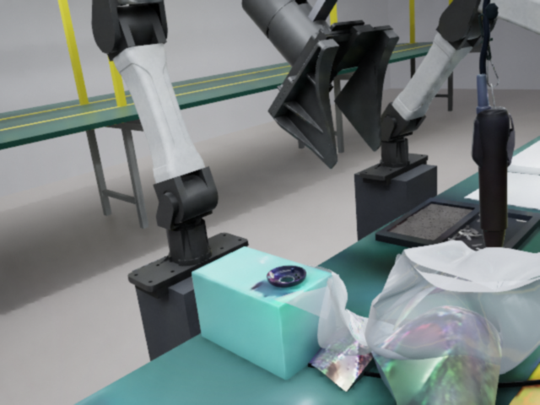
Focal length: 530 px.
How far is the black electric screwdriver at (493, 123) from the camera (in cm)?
59.6
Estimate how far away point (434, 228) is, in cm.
87.1
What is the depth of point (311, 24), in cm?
52.9
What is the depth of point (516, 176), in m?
1.101
